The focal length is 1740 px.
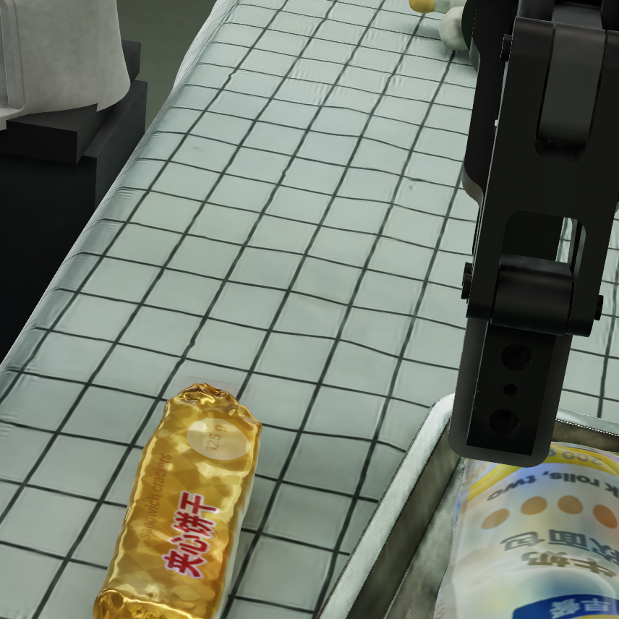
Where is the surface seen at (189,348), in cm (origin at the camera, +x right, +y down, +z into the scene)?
(-6.4, 2.1, 92.9)

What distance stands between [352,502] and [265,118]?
450 mm

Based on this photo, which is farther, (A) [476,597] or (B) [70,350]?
(B) [70,350]

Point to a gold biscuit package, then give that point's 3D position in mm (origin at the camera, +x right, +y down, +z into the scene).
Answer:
(186, 545), at (-49, 95, 700)

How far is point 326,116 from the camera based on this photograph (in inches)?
48.11

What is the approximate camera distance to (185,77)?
127.2 centimetres

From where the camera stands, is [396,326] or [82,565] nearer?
[82,565]

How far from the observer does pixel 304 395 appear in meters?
0.899

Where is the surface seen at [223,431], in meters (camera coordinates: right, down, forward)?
(-0.039, 0.054, 0.778)

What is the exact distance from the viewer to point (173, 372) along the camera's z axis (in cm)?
90.4

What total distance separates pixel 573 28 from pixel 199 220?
75.4 centimetres

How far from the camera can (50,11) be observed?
1110 mm

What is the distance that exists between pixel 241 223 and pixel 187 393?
0.279 meters

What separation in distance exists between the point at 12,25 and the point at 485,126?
78.6 cm

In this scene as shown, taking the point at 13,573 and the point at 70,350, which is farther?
the point at 70,350

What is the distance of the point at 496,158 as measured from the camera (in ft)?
1.058

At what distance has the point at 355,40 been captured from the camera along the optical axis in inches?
53.84

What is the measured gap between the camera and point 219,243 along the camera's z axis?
1.038 m
